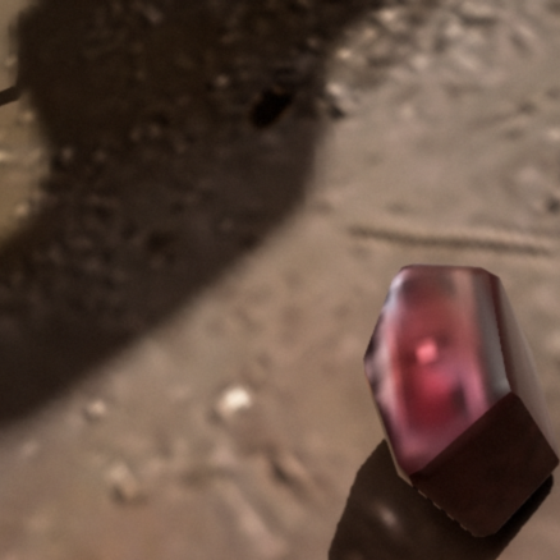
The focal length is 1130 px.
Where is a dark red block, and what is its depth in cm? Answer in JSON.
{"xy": [471, 376], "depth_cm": 21.9}
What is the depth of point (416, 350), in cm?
22.6
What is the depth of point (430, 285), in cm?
23.3
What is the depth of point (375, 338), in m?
0.233
